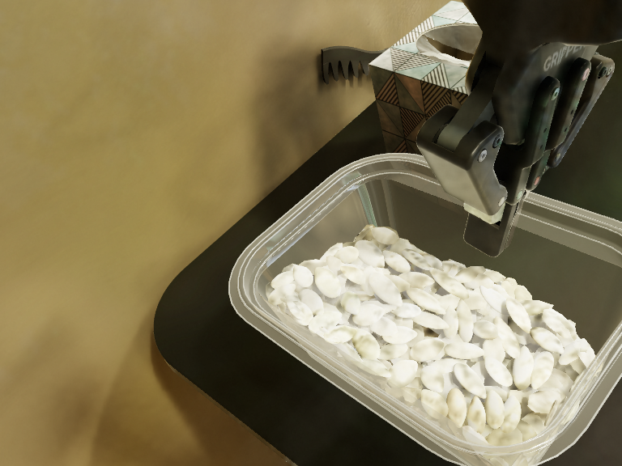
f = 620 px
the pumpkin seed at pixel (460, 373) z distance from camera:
283 mm.
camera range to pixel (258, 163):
602 mm.
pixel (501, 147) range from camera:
283 mm.
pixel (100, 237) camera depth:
499 mm.
